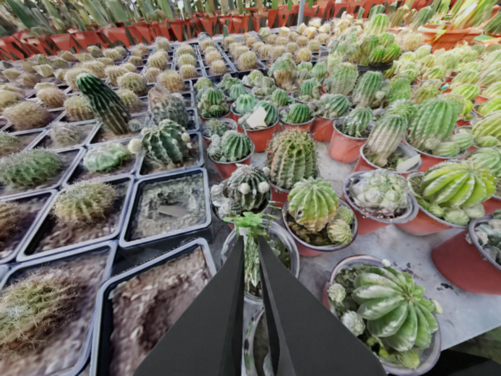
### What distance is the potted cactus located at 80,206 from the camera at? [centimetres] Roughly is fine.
25 cm

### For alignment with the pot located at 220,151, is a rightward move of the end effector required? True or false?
false

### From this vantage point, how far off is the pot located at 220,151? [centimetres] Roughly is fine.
37 cm

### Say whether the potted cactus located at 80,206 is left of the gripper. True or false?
true

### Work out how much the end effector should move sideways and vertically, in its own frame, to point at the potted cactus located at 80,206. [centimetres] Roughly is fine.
27 cm to the left, 6 cm down

